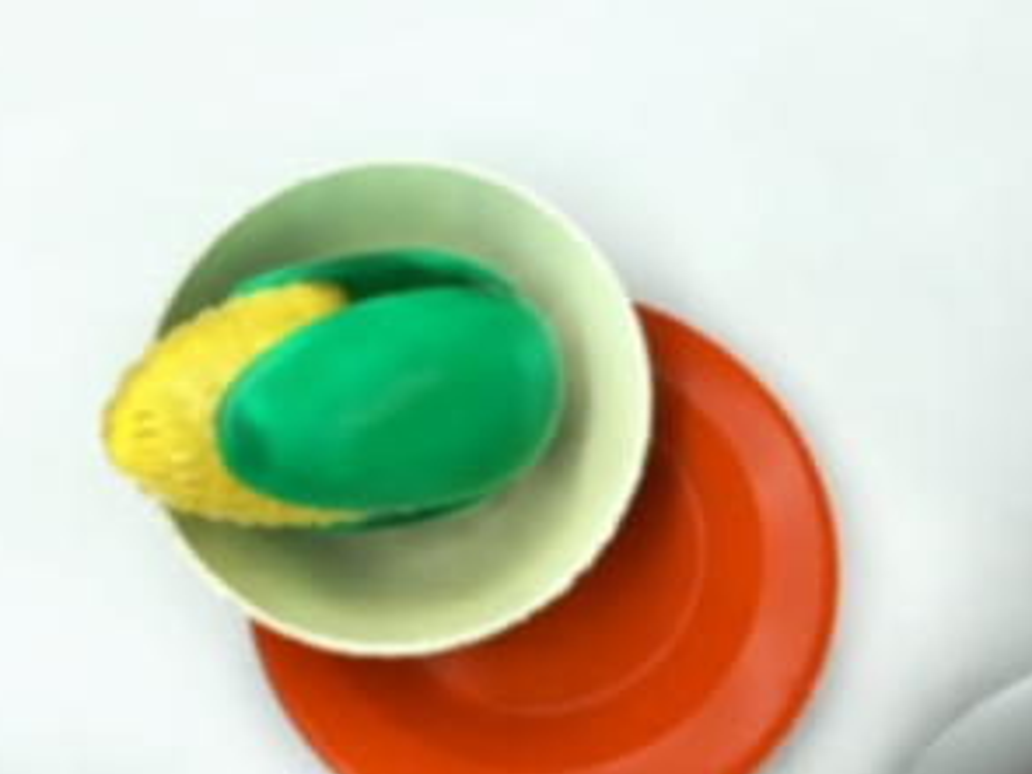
A grasp on the toy corn cob requires a jaw opening of about 42 mm.
The object referred to as the toy corn cob is roughly 67 mm long.
In this image, the depth of the toy corn cob is roughly 97 mm.
